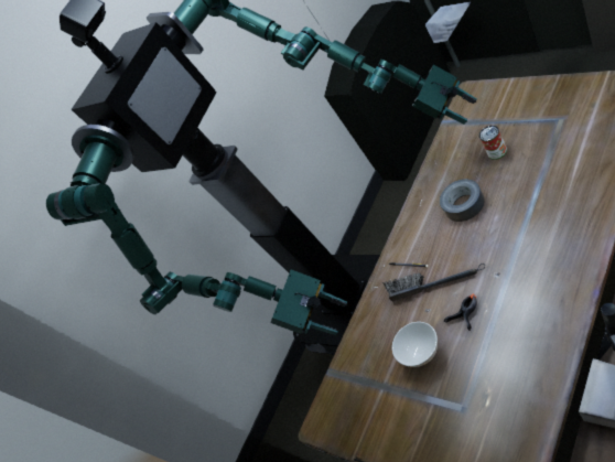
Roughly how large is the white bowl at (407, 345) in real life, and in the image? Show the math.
Actual size ~ 13.2 cm
Edges: (414, 321), (414, 367)
Size in pixels = 367 - 321 = 46 px
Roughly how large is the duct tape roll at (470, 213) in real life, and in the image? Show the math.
Actual size ~ 13.7 cm
Edges: (443, 210), (481, 190)
Size in pixels = sqrt((481 - 443)**2 + (210 - 190)**2) = 43 px
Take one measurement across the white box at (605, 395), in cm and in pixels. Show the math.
Actual size ~ 15.3 cm
Edges: (598, 424), (613, 365)
Size in pixels = sqrt((613 - 598)**2 + (424 - 365)**2) = 61 px
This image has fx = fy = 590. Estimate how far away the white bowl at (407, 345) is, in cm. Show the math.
Distance from the camera = focal length * actual size / size in pixels = 590 * 13.2 / 46 = 169.3 cm
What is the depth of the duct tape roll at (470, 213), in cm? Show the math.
Distance from the camera = focal length * actual size / size in pixels = 590 * 13.7 / 43 = 188.0 cm
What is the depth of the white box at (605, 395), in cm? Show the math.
Distance from the camera = focal length * actual size / size in pixels = 590 * 15.3 / 61 = 148.0 cm
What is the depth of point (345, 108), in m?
3.103
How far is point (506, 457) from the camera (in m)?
1.486
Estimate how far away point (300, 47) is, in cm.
188.9
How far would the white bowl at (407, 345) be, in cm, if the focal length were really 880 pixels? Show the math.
Distance from the camera = focal length * actual size / size in pixels = 880 * 13.2 / 46 = 252.5 cm
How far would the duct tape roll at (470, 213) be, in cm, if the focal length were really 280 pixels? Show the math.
Distance from the camera = focal length * actual size / size in pixels = 280 * 13.7 / 43 = 89.2 cm
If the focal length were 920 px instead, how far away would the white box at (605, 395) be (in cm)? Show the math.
Distance from the camera = focal length * actual size / size in pixels = 920 * 15.3 / 61 = 230.8 cm
